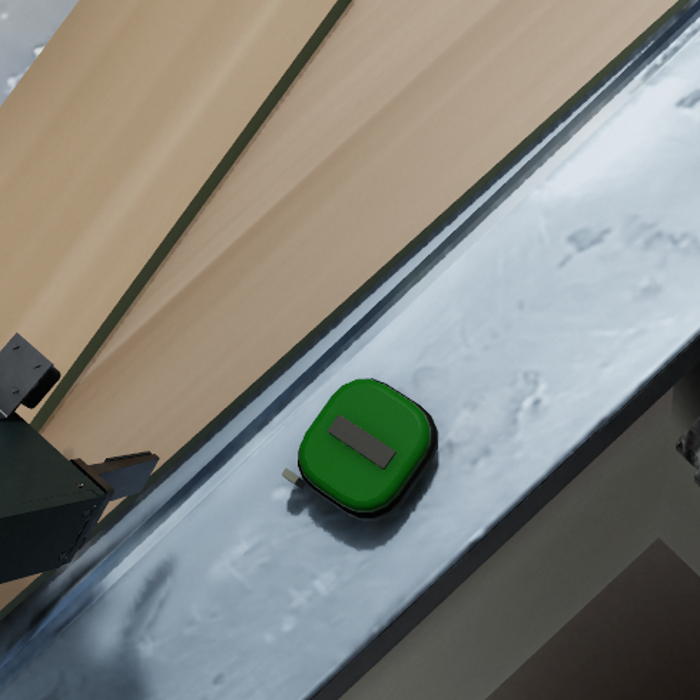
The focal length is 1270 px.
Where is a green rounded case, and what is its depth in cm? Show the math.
Position in the image: (385, 433)
Endpoints: (331, 502), (403, 394)
Size in pixels = sqrt((403 - 331)**2 + (502 - 394)**2) = 130 px
Physical size ~ 7.2 cm
Depth = focal length * physical size / size in pixels = 1270 * 7.2 / 130 = 70.3 cm
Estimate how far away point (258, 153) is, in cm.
80.1
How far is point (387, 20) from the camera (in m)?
0.801
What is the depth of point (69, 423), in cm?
78.7
